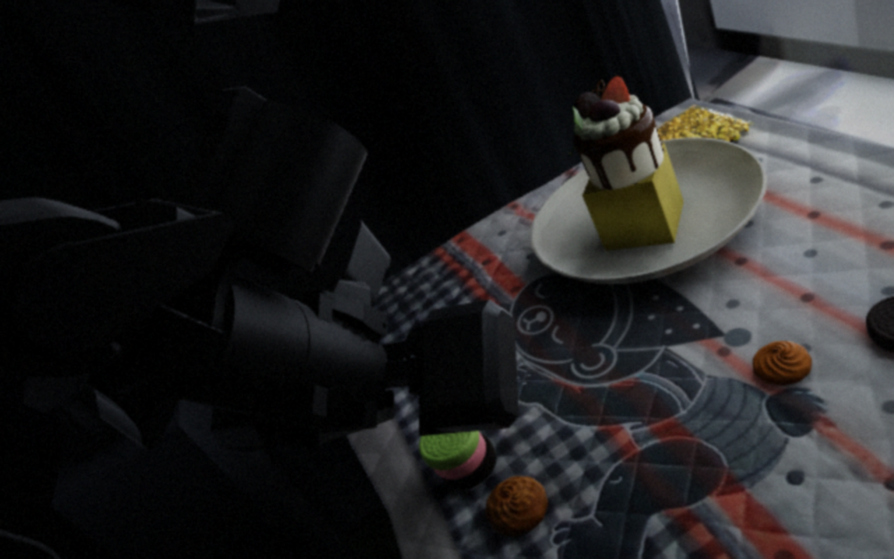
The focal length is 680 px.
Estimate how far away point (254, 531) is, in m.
0.755
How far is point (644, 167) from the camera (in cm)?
52.5
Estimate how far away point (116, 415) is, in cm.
26.7
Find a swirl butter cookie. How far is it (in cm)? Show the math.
Pixel: (521, 496)
Opposite edges: (493, 529), (538, 483)
Apparent size = sqrt((538 - 493)**2 + (529 - 483)**2) = 64 px
Actual size ~ 3.9 cm
Depth = focal length * actual size / apparent size = 680 * 3.9 / 64 = 41.4 cm
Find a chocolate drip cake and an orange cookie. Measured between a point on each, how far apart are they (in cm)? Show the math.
Chocolate drip cake: pixel (623, 132), depth ~ 51.1 cm
Orange cookie: pixel (794, 357), depth ~ 41.3 cm
Gap in the image plane ~ 17.5 cm
Depth gap = 51.1 - 41.3 = 9.8 cm
Straight-line distance = sqrt(gap in the image plane**2 + depth gap**2) = sqrt(17.5**2 + 9.8**2) = 20.1 cm
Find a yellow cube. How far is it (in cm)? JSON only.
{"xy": [654, 206], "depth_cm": 53.6}
